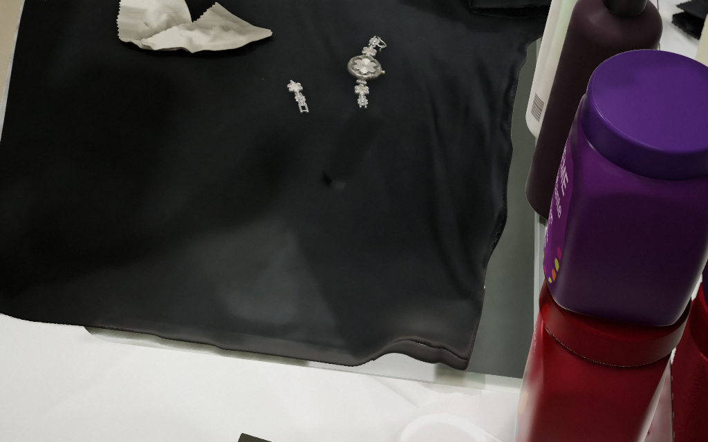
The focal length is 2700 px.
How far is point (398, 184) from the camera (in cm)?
215.7
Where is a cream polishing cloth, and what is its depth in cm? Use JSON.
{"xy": [152, 28], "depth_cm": 224.2}
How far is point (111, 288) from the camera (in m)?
2.031
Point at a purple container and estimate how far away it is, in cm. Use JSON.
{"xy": [646, 256], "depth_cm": 178.1}
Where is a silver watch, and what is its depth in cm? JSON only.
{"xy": [363, 71], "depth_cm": 223.7}
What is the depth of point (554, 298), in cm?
184.7
